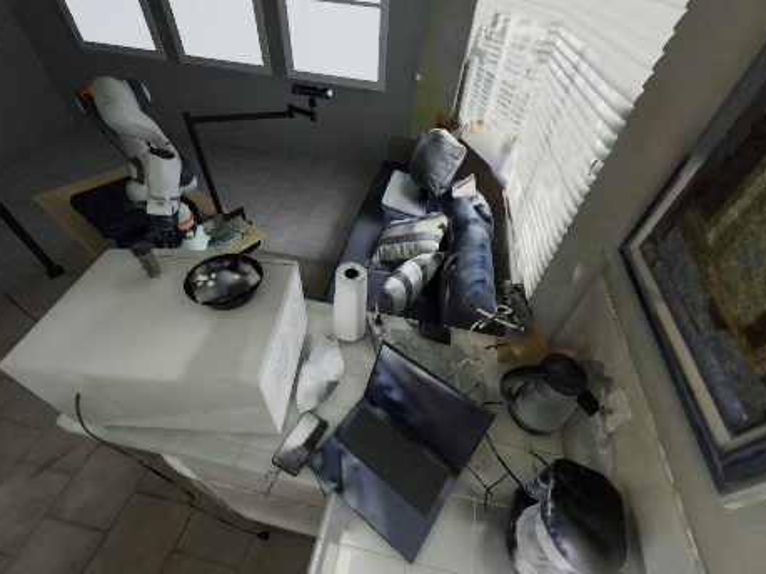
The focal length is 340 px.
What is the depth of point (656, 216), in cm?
72.0
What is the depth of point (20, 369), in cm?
70.0
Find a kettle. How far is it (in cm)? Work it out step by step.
Pixel: (549, 379)
Endpoints: (515, 368), (572, 410)
Size in the image = sqrt((572 - 515)**2 + (410 - 368)**2) = 71 px
Actual size ~ 17.2 cm
Depth = focal length * actual size / size in the image = 340 * 17.2 / 71 = 82.4 cm
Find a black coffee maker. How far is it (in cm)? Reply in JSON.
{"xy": [579, 536], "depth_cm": 61.4}
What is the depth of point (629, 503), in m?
0.658
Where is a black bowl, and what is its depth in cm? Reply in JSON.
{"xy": [221, 304], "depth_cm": 77.2}
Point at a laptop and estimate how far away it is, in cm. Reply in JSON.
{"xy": [389, 443], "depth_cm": 91.5}
